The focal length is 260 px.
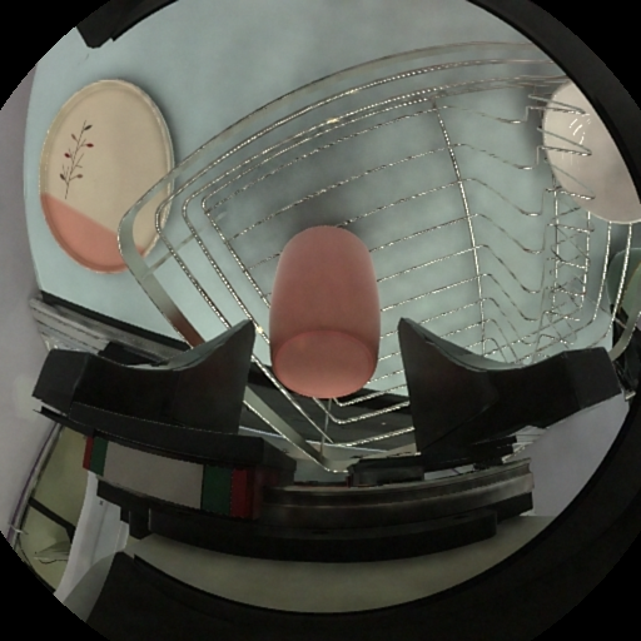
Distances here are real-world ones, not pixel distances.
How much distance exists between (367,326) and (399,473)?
0.07 meters

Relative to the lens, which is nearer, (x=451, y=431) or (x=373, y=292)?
(x=451, y=431)

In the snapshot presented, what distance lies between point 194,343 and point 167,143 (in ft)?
0.55

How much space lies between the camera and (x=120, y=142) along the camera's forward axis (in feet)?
0.50

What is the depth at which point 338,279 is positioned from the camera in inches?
5.34

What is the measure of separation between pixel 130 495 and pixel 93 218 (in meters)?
0.30

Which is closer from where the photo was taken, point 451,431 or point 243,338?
point 451,431

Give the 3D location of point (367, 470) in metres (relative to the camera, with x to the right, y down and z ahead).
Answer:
(0.014, 0.046, 0.071)

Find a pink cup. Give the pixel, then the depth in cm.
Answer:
(337, 334), 11.6 cm

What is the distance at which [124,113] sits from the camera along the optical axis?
137 millimetres

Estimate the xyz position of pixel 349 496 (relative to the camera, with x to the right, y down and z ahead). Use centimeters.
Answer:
(0.4, 2.6, 3.3)

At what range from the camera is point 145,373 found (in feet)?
0.19

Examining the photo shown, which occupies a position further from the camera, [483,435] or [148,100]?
[148,100]

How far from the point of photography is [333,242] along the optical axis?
167mm

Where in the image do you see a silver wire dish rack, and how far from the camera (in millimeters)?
(165, 308), 138 millimeters

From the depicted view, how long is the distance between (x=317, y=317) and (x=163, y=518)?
100mm

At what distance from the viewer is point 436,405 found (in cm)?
9.6

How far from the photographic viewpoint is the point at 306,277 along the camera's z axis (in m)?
0.14

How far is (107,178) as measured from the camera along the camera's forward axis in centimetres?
17.2
